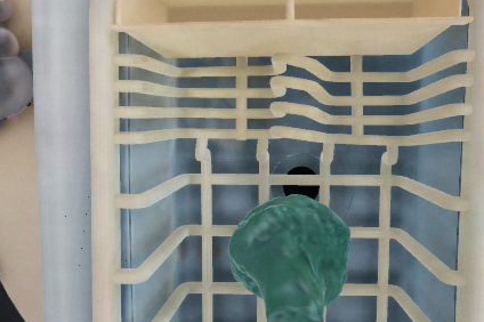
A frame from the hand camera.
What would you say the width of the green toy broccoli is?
5 cm
